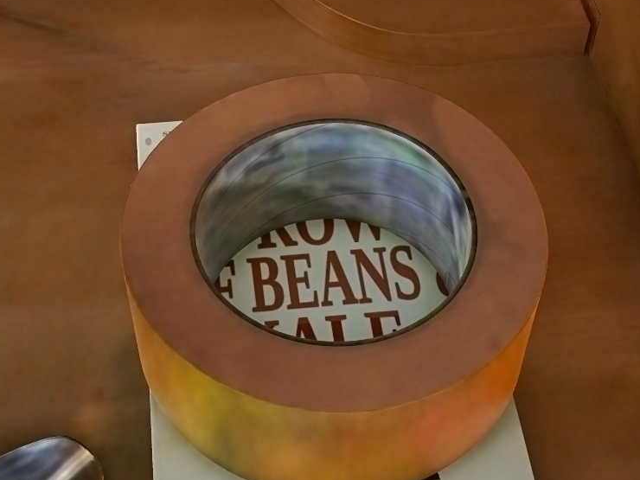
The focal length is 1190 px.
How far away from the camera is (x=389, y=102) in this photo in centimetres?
35.6

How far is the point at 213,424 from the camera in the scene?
1.036 feet

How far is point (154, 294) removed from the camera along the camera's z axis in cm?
31.2

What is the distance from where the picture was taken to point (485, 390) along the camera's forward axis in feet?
1.029

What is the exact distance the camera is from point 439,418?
307 millimetres

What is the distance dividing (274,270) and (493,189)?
78mm

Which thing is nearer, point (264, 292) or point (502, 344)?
point (502, 344)

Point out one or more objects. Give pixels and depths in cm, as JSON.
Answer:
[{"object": "orange tape roll", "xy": [312, 430], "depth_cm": 29.9}]

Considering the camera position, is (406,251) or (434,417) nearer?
(434,417)

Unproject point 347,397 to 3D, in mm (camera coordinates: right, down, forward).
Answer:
(7, 39, 295)

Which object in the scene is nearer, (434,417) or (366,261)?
(434,417)

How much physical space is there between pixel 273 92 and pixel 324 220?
1.99 inches

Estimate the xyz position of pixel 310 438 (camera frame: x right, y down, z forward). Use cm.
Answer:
(-0.2, 5.0, 30.3)

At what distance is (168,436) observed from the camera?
33.8cm

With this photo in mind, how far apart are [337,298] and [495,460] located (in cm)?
7.0

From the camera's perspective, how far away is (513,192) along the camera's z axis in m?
0.336

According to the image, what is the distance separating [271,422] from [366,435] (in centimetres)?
2.4

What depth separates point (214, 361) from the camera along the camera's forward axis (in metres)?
0.300
